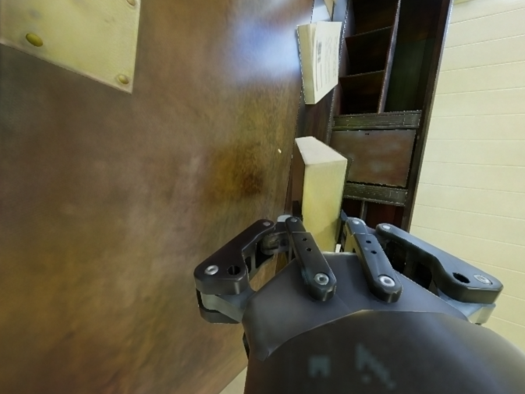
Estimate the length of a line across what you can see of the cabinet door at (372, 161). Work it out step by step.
Real size: about 15.3 cm
Edge pixels: (372, 130), (372, 183)
Apparent size = 183 - 130 = 53 px
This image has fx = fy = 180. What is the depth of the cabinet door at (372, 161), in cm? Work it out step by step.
Distance from the camera = focal length * real size / apparent size = 180 * 15.3 / 53 = 52.0 cm
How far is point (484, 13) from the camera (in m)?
0.62
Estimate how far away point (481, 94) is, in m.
0.63
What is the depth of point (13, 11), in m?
0.11
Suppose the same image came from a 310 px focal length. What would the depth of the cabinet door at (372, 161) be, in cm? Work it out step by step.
Distance from the camera = focal length * real size / apparent size = 310 * 15.3 / 53 = 89.5 cm
